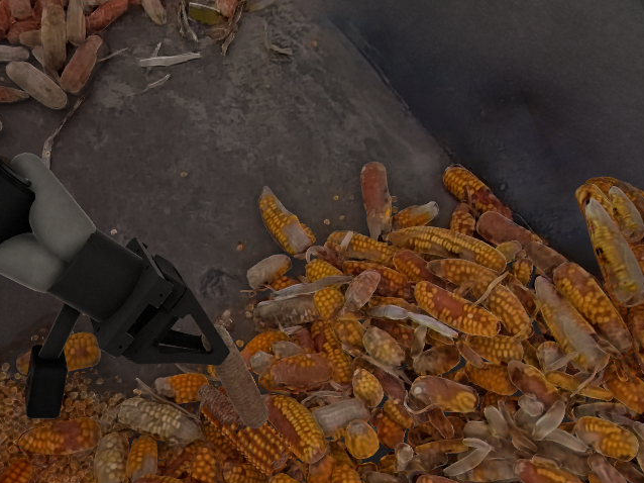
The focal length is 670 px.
- The thick reddish-brown cob @ (81,75) is it farther from camera than the bare corn cob @ (252,413)? Yes or no?
- Yes.
- What depth does the camera see pixel (642,359) at? A rough figure will do.
- Estimated at 65 cm.
- Judging from the image, how far is the thick reddish-brown cob @ (81,75) from the pale corn ear @ (111,449)? A rough figure will do.
- About 48 cm, straight-line.
- The pale corn ear @ (111,449) — depth? A rough figure will do.
- It's 66 cm away.
- From where this photo was taken, how far away is pixel (489,305)? A rough figure will do.
- Roughly 73 cm.
- Depth-wise, which is further back, pixel (415,308) or pixel (9,55)?
- I'd go with pixel (9,55).
- Distance of pixel (401,230) from the lens? A rough figure will do.
- Approximately 80 cm.
- What's the camera depth reading for pixel (384,309)? A rough figure will do.
- 72 cm or so.
